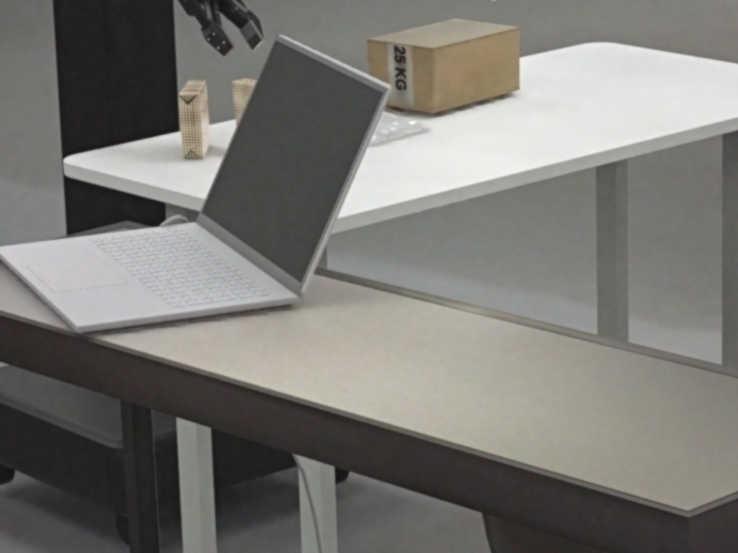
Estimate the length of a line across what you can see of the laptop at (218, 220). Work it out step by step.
True span ≈ 41.4 cm
Edge pixels: (75, 331), (391, 88)
Apparent span = √((391 − 75)² + (331 − 88)²) = 399 px
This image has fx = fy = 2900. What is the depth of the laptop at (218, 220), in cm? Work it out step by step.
Distance = focal length × true span ÷ apparent span = 2900 × 41.4 ÷ 399 = 300.9 cm
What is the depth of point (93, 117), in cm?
511.6
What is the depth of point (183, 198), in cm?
416.2
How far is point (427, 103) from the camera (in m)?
4.584
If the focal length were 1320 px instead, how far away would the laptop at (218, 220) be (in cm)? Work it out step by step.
Distance = focal length × true span ÷ apparent span = 1320 × 41.4 ÷ 399 = 137.0 cm
